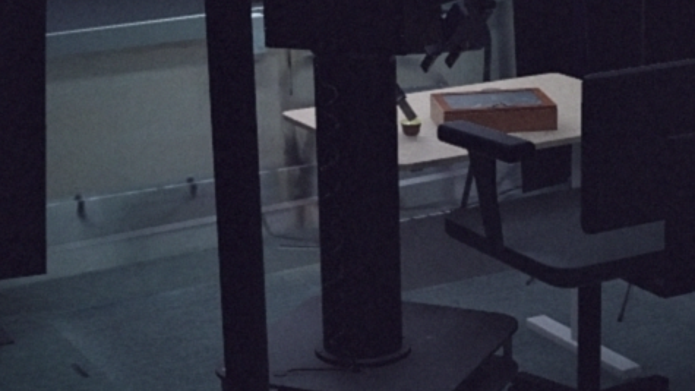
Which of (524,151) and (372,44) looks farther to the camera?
(524,151)

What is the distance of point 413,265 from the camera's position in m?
4.07

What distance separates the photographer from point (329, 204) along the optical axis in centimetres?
319.9

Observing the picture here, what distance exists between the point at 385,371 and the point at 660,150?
693 millimetres

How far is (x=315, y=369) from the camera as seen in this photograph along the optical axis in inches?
129.04

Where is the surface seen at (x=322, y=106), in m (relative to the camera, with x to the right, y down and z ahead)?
(-0.047, -0.169, 3.195)

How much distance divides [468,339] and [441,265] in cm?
68.9

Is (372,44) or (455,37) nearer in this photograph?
(372,44)

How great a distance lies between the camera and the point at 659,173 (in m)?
3.33

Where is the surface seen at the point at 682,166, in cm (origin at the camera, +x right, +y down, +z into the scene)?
(65.8, -5.7, 331.1)

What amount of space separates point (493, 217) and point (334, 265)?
41.0cm

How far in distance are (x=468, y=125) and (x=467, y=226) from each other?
0.26m

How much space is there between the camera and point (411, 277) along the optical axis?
4.07 m

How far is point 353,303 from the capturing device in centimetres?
327.2

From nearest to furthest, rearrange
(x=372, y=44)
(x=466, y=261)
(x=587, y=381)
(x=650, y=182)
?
(x=372, y=44) → (x=650, y=182) → (x=587, y=381) → (x=466, y=261)

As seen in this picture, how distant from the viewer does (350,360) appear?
3.30 m

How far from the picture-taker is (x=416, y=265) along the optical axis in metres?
4.07
